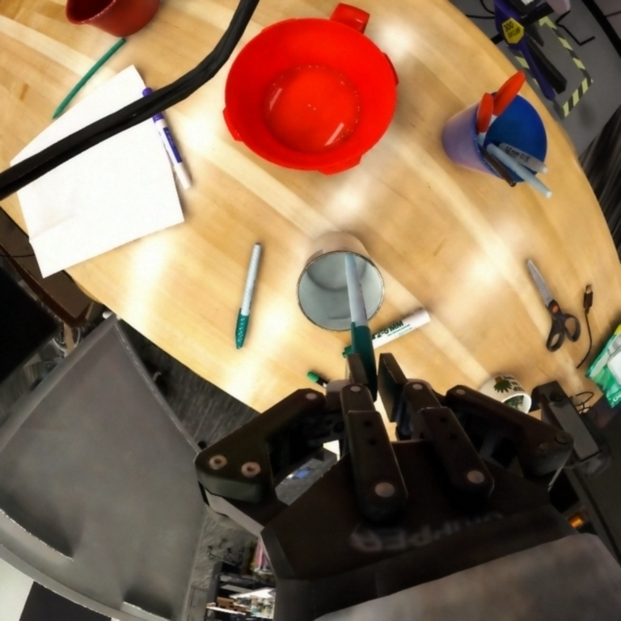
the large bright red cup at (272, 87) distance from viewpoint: 10 in
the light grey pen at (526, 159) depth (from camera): 7 in
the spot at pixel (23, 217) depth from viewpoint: 12 in
